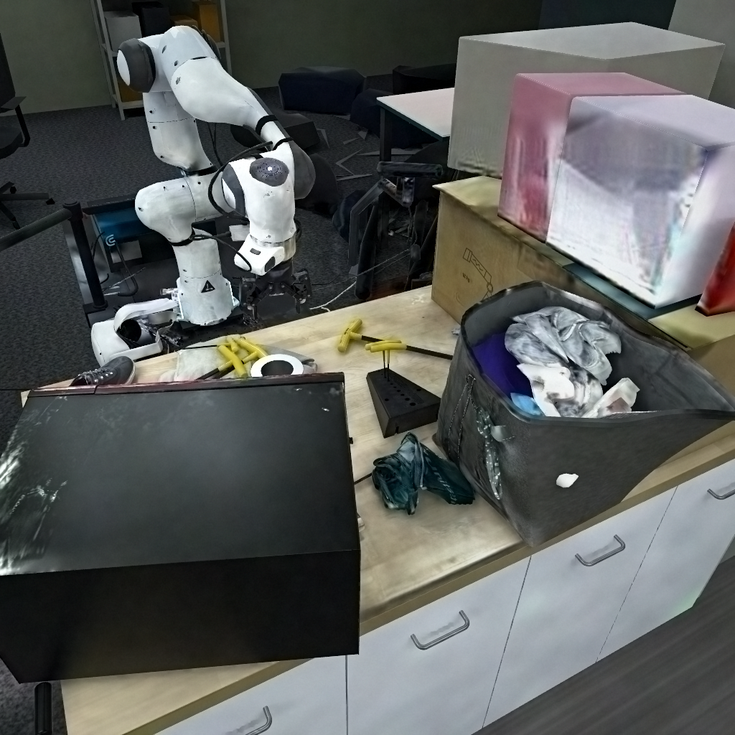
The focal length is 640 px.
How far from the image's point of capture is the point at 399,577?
1052 millimetres

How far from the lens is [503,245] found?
4.475 ft

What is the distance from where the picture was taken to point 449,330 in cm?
161.5

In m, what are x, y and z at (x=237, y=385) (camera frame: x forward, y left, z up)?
(0.981, 0.199, -0.028)

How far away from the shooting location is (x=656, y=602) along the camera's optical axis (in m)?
1.685

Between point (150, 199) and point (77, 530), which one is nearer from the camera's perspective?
point (77, 530)

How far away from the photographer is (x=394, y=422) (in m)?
1.295

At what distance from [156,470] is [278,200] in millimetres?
532

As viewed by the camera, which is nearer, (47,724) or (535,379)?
(47,724)

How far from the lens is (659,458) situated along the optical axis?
104.7 centimetres

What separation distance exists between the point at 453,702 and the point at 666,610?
0.739 m

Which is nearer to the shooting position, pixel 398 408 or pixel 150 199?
pixel 398 408

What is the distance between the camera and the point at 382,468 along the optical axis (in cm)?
119.7

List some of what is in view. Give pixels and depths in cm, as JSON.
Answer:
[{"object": "crumpled dark teal fabric", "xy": [452, 487], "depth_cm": 116.5}, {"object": "rectangular box", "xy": [642, 210], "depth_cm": 102.3}, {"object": "black microwave", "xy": [93, 575], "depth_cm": 75.0}, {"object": "crumpled grey cloth", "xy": [576, 336], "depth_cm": 110.3}, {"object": "white curved shell", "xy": [124, 338], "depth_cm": 163.4}]

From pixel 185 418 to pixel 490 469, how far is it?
0.475 m

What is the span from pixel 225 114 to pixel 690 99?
0.850m

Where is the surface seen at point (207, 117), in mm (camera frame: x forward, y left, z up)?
(1275, 320, 499)

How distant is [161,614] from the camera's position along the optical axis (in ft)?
2.681
